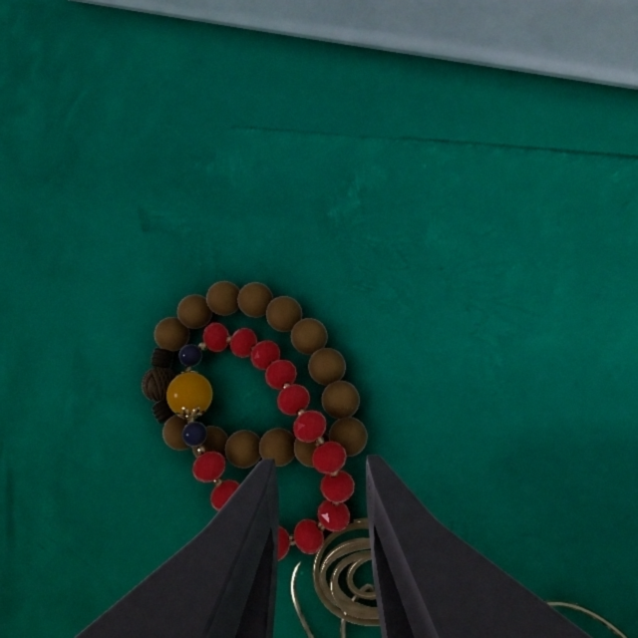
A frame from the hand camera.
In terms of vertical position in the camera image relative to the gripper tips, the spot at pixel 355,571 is further down.
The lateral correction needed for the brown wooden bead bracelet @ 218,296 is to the left.
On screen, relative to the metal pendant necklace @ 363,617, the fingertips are higher.
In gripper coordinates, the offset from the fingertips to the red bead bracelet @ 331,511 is 0.3 cm to the right, 3.6 cm down and 2.5 cm forward.
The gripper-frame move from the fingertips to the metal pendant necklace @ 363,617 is 1.3 cm to the right, 6.2 cm down and 0.9 cm forward.
